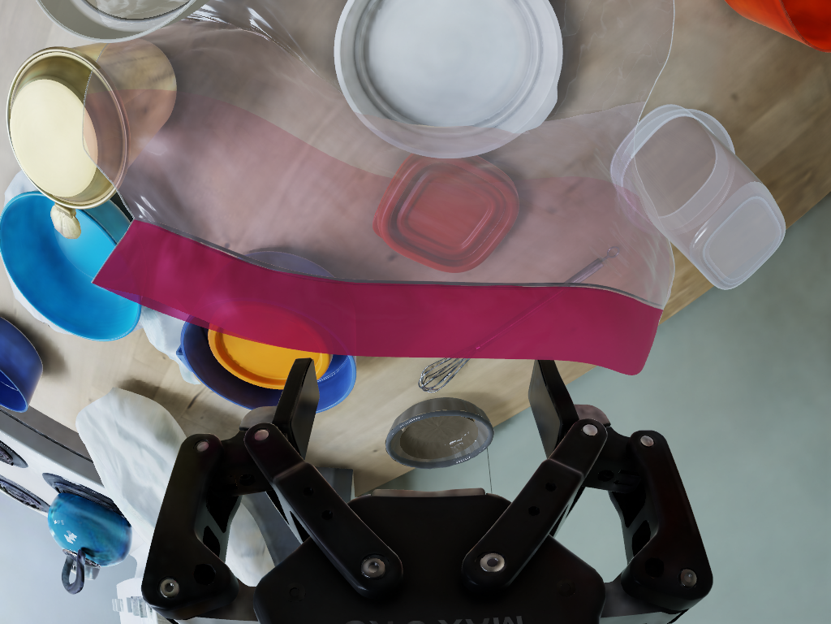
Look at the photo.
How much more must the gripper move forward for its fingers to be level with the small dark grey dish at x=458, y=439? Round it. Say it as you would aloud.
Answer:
Five inches
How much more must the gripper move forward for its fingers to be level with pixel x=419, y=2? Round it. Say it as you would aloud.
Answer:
Two inches
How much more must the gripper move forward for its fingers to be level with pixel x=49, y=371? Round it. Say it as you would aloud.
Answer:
Four inches
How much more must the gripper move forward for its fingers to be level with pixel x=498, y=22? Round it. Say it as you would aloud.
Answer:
Two inches
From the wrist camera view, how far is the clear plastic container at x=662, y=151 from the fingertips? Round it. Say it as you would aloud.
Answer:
Six inches
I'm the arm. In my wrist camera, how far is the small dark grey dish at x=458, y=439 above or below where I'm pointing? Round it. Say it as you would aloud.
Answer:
Down by seven inches
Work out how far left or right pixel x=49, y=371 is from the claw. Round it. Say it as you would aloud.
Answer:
Left by fifteen inches
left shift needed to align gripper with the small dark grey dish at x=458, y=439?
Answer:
No
